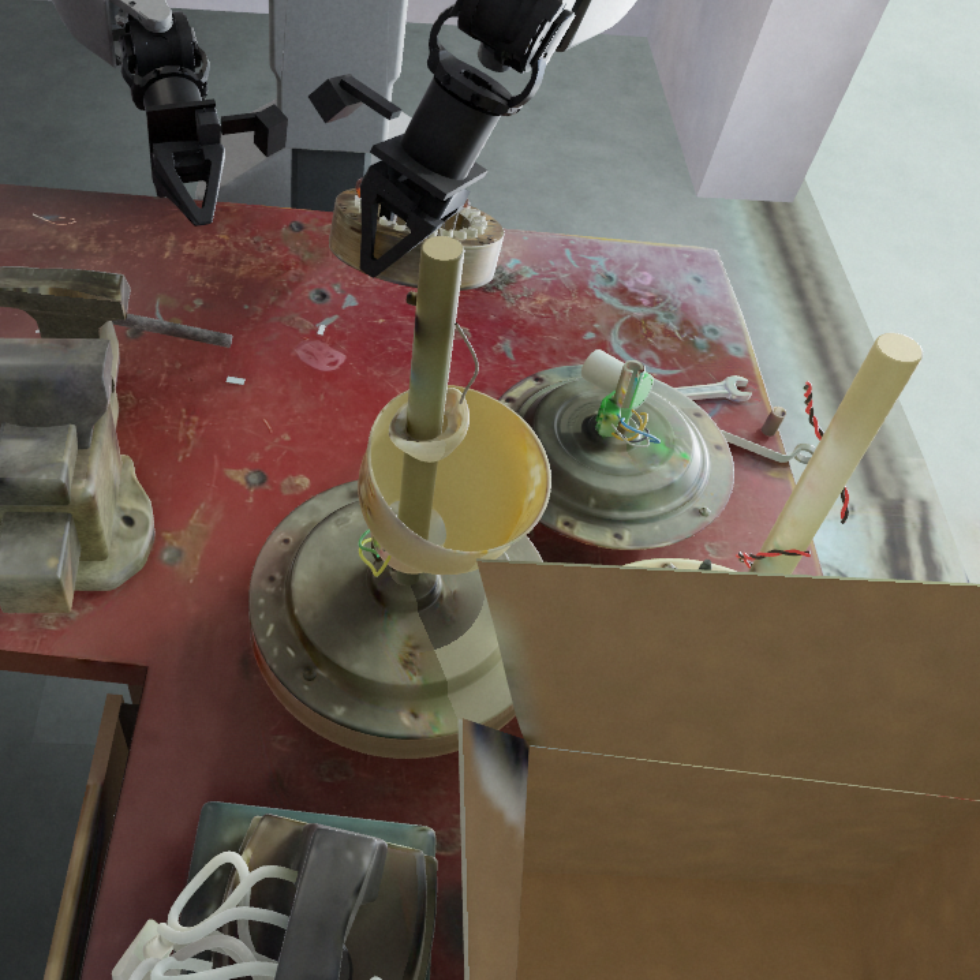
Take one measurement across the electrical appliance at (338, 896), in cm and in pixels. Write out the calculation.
True size ≈ 14.8 cm
Opposite edges: (178, 896), (436, 896)
Apparent size = 436 − 178 = 258 px
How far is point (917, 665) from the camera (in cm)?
50.7
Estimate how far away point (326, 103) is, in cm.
77.0
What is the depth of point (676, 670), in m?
0.507
